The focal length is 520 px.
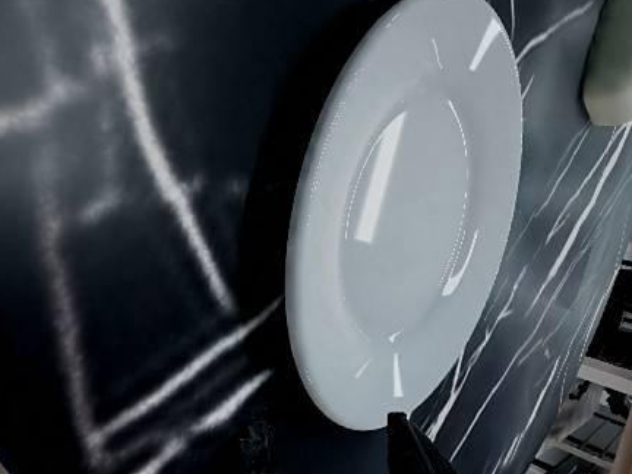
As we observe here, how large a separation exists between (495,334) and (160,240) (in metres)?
0.255

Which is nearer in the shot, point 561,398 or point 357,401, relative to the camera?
point 357,401

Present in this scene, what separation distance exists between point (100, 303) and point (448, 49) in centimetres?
13.3

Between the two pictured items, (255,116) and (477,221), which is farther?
(477,221)

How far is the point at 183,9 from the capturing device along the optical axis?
0.107 m

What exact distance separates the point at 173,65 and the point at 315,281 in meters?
0.063

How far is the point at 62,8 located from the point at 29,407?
73 millimetres

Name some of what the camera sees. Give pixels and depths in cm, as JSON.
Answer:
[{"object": "white plate", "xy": [416, 183], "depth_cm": 18.8}]

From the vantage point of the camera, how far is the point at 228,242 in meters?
0.130

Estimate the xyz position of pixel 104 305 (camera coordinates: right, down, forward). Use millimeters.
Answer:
(-44, 14, 107)

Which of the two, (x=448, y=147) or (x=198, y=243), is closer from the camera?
(x=198, y=243)

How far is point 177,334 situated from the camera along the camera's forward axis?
0.123 meters

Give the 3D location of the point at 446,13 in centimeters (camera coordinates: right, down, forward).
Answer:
(4.0, -6.7, 16.0)

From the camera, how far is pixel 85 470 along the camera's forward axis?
0.111m

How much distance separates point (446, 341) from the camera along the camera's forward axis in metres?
0.224

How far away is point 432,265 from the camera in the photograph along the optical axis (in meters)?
0.214

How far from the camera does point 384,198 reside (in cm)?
17.4

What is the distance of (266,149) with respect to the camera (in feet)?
0.436
